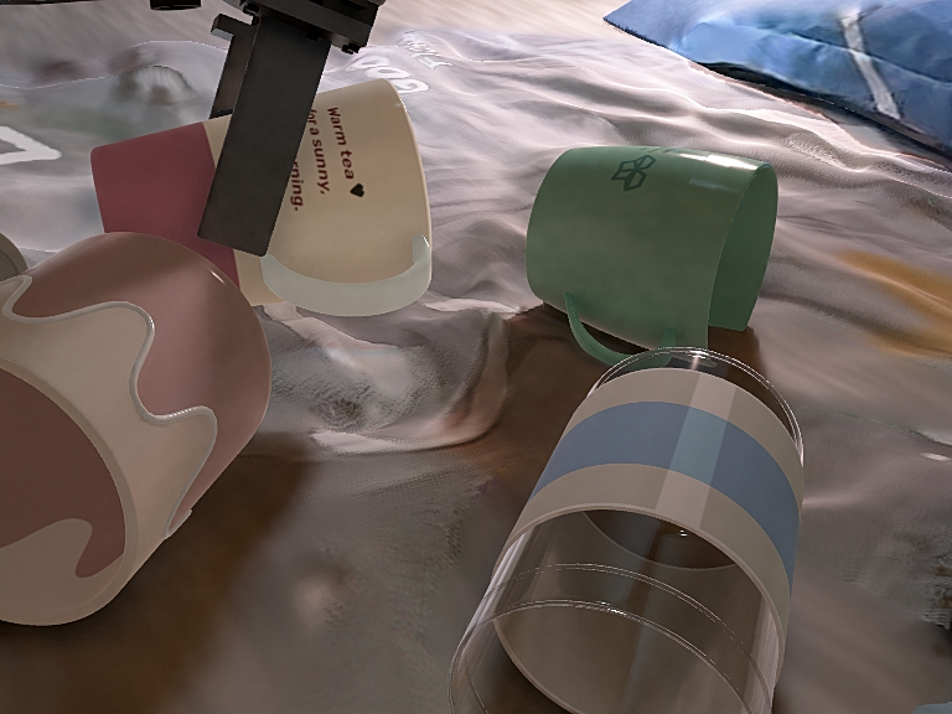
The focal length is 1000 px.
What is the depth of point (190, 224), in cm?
33.3
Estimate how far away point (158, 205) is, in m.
0.330
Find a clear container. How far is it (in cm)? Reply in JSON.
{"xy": [635, 588], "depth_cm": 21.8}
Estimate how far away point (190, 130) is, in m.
0.347
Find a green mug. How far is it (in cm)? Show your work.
Pixel: (631, 270)
Endpoints: (639, 345), (659, 146)
Span in the image = √((659 − 639)² + (345 − 146)²) = 200 px
Physical span ≈ 8.6 cm
Distance = focal length × physical span / span in the image = 1000 × 8.6 / 200 = 43.0 cm
